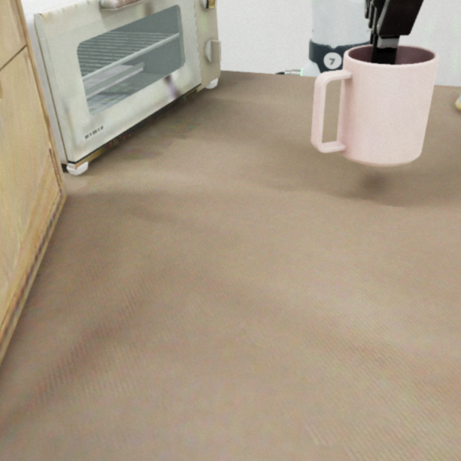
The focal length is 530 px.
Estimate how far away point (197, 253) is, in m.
0.479
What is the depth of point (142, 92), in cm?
71.6
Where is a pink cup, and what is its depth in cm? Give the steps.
Position in the image: (390, 122)
Opposite edges: (314, 90), (428, 112)
Span in the image = √((428 - 314)² + (112 - 90)²) = 116 px
Physical span ≈ 10.2 cm
Depth = focal length × physical span / span in the image = 530 × 10.2 / 116 = 46.6 cm
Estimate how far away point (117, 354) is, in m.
0.381
